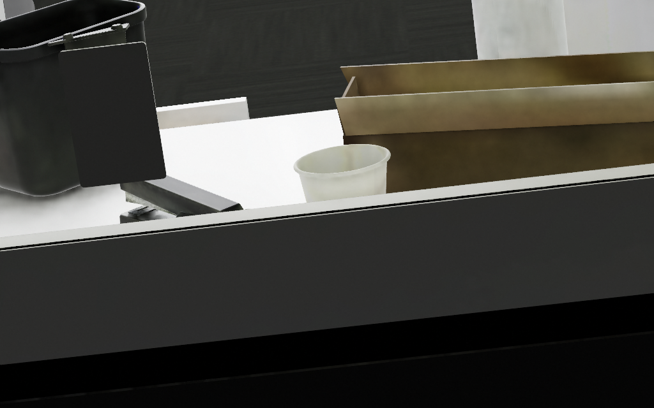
What is the depth value of the spot at [570, 264]?
[1] 1.05 m
[2] 0.37 m
[3] 1.78 m
[4] 0.62 m

3

What's the range from the camera to the spot at [42, 329]?
[1] 1.80 m
[2] 3.61 m

1

Need depth of the spot at [226, 194] from the camera.
[1] 3.92 m
[2] 7.10 m
[3] 2.16 m

3

